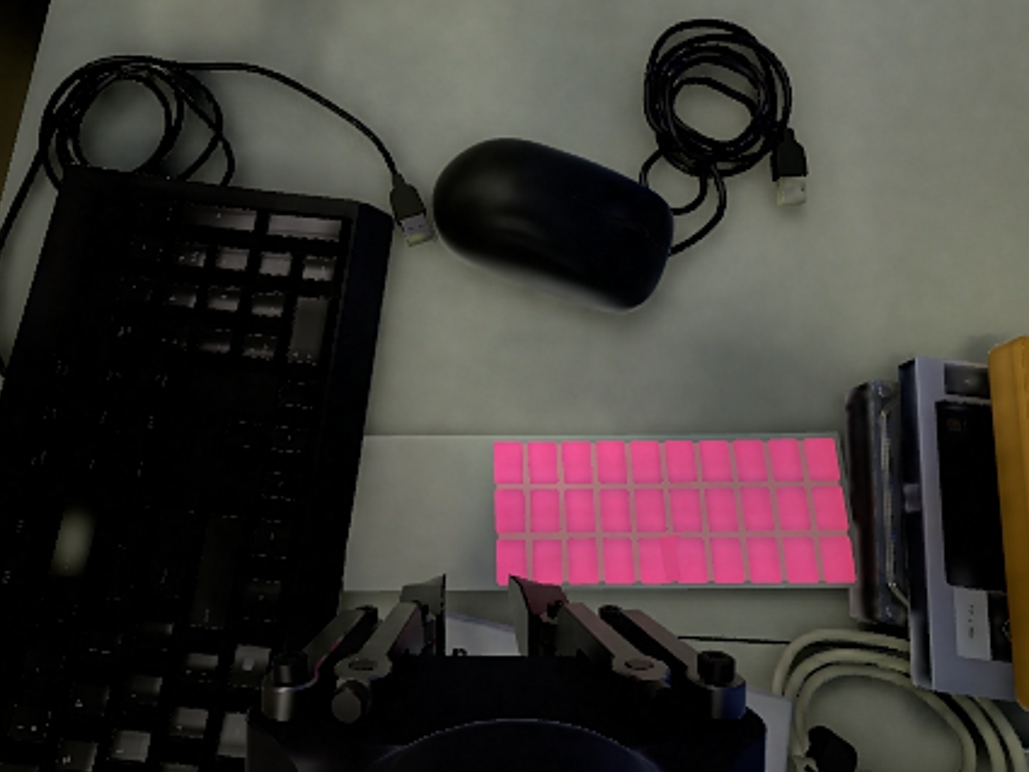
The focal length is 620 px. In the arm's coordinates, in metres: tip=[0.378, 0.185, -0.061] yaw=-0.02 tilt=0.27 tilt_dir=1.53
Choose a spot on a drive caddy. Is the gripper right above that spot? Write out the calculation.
Drive caddy: pixel (967, 584)
Spot straight below the gripper: (473, 580)
Offset right in the image ≈ 0.193 m
Offset up in the image ≈ -0.001 m
Image right, in the arm's axes = (cos(yaw), sin(yaw)) = (cos(-0.02), sin(-0.02)) = (1.000, -0.020)
Image up, in the arm's axes = (-sin(yaw), cos(yaw)) = (0.020, 1.000)
Move = offset right · image right + offset up · image up = 0.193 · (1.000, -0.020) + (-0.001) · (0.020, 1.000) = (0.193, -0.005) m
Goal = tip + move = (0.378, 0.185) + (0.193, -0.005) = (0.571, 0.180) m
Distance to move = √(0.193² + (-0.005)²) = 0.193 m
Lined up (within 0.02 m)? 0.193 ≥ 0.02, so no
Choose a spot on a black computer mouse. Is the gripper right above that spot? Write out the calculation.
Black computer mouse: pixel (562, 231)
Spot straight below the gripper: (473, 580)
Offset right in the image ≈ 0.038 m
Offset up in the image ≈ 0.145 m
Image right, in the arm's axes = (cos(yaw), sin(yaw)) = (cos(-0.02), sin(-0.02)) = (1.000, -0.020)
Image up, in the arm's axes = (-sin(yaw), cos(yaw)) = (0.020, 1.000)
Move = offset right · image right + offset up · image up = 0.038 · (1.000, -0.020) + 0.145 · (0.020, 1.000) = (0.041, 0.144) m
Goal = tip + move = (0.378, 0.185) + (0.041, 0.144) = (0.419, 0.329) m
Distance to move = √(0.041² + 0.144²) = 0.150 m
Lined up (within 0.02 m)? 0.150 ≥ 0.02, so no
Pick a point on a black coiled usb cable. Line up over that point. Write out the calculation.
Black coiled usb cable: pixel (785, 153)
Spot straight below the gripper: (473, 580)
Offset right in the image ≈ 0.152 m
Offset up in the image ≈ 0.199 m
Image right, in the arm's axes = (cos(yaw), sin(yaw)) = (cos(-0.02), sin(-0.02)) = (1.000, -0.020)
Image up, in the arm's axes = (-sin(yaw), cos(yaw)) = (0.020, 1.000)
Move = offset right · image right + offset up · image up = 0.152 · (1.000, -0.020) + 0.199 · (0.020, 1.000) = (0.156, 0.196) m
Goal = tip + move = (0.378, 0.185) + (0.156, 0.196) = (0.534, 0.381) m
Distance to move = √(0.156² + 0.196²) = 0.251 m
Lined up before the move (within 0.02 m)? 0.251 ≥ 0.02, so no
